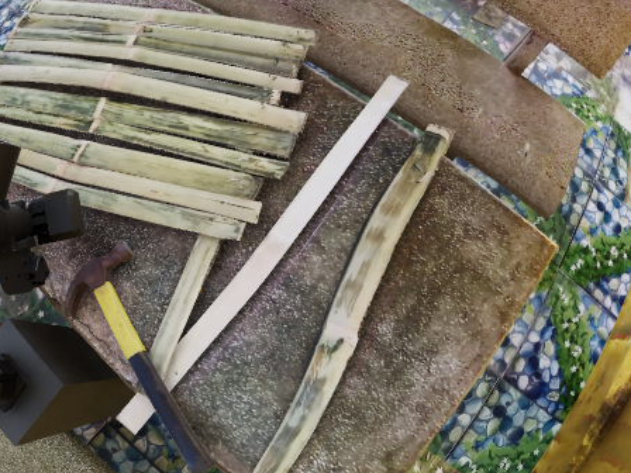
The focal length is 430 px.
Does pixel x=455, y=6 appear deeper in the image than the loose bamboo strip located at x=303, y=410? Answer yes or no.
yes
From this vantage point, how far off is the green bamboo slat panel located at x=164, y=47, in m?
0.610 meters
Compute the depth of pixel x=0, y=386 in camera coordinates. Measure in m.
0.410 meters
